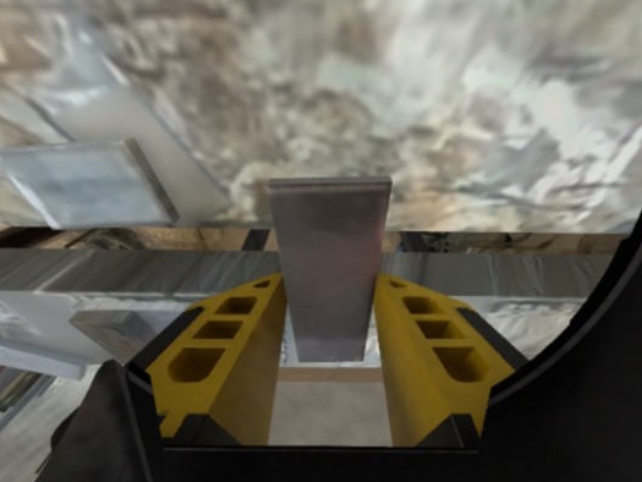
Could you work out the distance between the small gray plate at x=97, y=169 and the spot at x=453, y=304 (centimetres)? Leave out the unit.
13
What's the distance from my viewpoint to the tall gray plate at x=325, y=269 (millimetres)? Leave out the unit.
92
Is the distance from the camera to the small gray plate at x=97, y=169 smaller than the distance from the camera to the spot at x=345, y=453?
no
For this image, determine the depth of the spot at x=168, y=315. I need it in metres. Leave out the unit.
0.14
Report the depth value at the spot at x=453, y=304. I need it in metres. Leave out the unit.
0.07
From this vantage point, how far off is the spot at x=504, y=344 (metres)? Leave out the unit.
0.06
